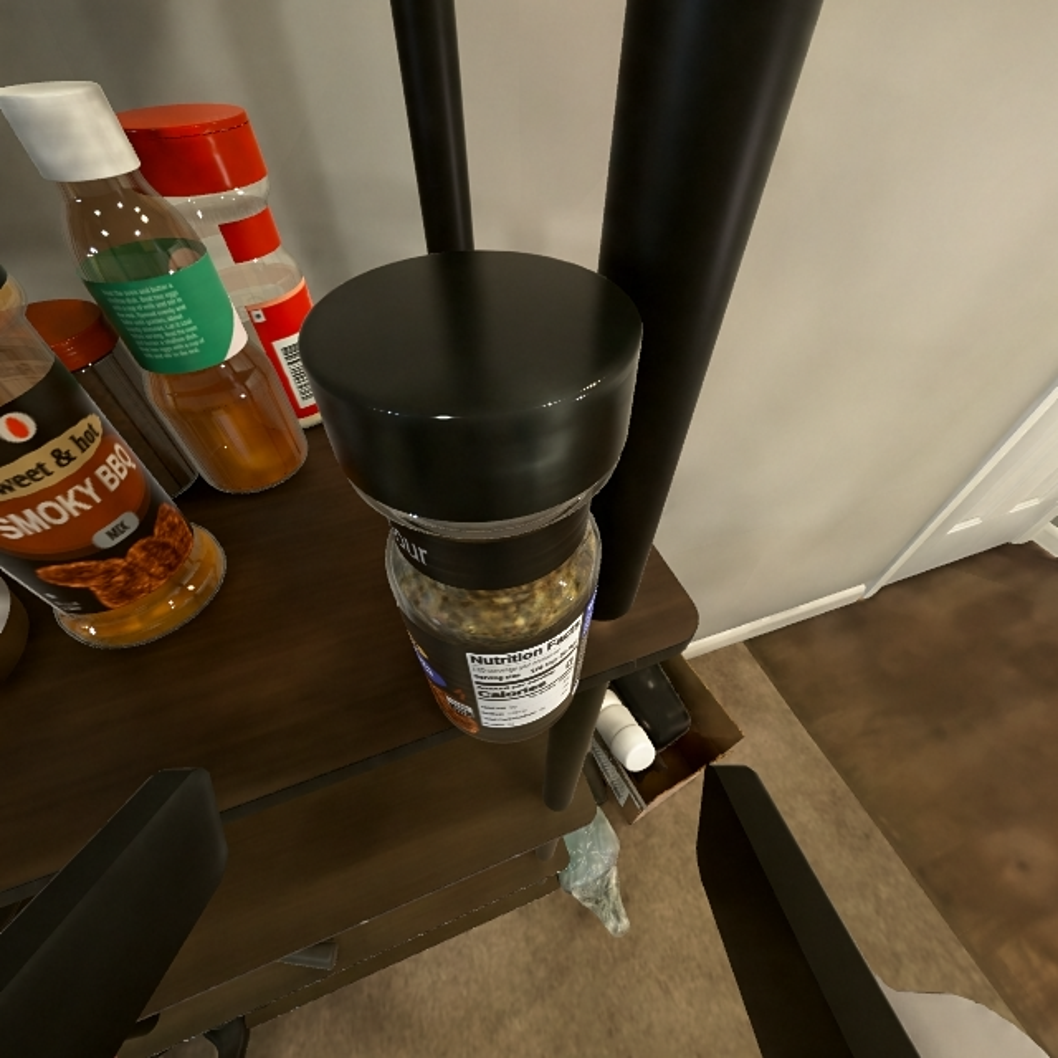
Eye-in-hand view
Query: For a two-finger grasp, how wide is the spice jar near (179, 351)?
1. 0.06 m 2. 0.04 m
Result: 2. 0.04 m
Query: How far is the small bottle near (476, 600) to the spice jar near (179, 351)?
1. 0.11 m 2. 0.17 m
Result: 2. 0.17 m
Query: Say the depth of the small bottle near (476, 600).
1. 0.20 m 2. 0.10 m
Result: 2. 0.10 m
